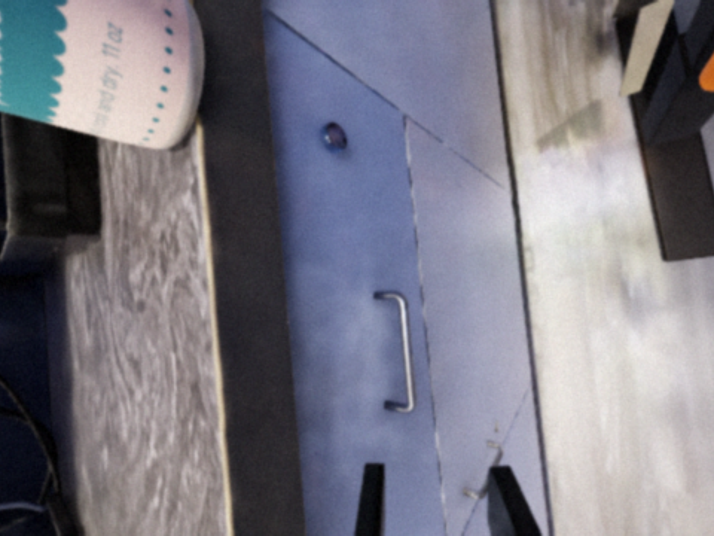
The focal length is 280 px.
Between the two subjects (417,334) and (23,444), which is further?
(23,444)

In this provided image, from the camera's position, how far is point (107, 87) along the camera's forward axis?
0.384 ft

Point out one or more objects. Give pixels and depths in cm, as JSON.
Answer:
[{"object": "black dish rack", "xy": [52, 167], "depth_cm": 24.8}, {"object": "cabinet door", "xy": [458, 227], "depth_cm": 38.8}]

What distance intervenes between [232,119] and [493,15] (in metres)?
1.019

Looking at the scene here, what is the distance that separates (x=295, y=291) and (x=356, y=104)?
174 millimetres

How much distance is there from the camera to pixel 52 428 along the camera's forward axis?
543mm

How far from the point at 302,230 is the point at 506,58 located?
0.998m

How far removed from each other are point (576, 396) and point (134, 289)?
96.4cm

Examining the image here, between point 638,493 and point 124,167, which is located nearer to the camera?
point 124,167

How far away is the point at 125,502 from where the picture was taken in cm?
24.8

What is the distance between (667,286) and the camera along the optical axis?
54.2cm

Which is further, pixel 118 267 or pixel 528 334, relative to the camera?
pixel 528 334

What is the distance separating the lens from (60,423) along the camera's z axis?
0.482 meters

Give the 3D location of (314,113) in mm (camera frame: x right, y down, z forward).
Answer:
(-26, -113, 211)

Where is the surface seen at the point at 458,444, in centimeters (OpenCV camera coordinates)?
(13.2, 21.7, 32.2)

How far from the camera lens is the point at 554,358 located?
713mm

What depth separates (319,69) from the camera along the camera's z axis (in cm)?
21.8

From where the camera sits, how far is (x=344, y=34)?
0.244 m
